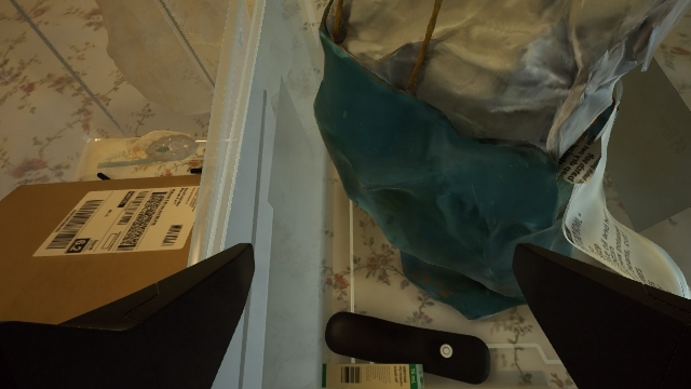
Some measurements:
Along the camera's viewing axis, the paper receipt seen at (x=593, y=229) is 25 cm out.
Seen from the camera, of pixel (x=483, y=7) and the black rounded slab seen at (x=346, y=326) the further one is the black rounded slab seen at (x=346, y=326).
Pixel (x=523, y=189) sits 21 cm from the camera.
The distance from the camera to pixel (x=490, y=99) comes out to 18 cm.
Pixel (x=191, y=305) appears at a camera distance of 7 cm.
